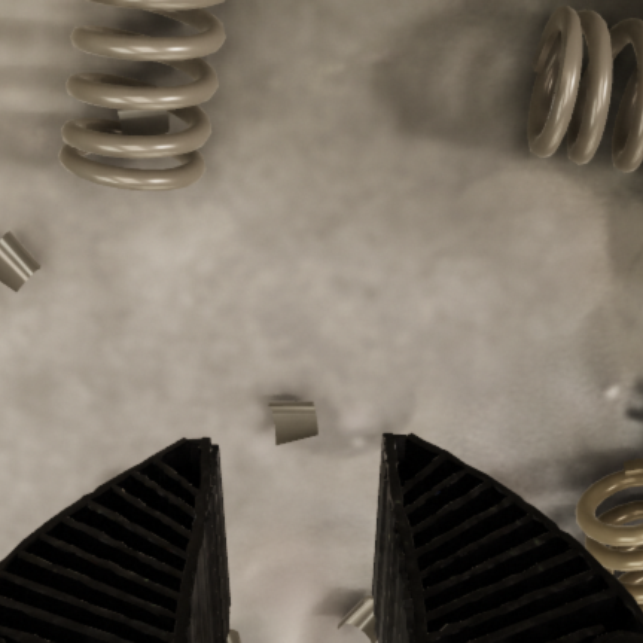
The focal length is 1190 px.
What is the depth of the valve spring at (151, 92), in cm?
20.5
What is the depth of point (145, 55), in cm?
19.4
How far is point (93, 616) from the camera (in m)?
0.124
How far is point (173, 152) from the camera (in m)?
0.203
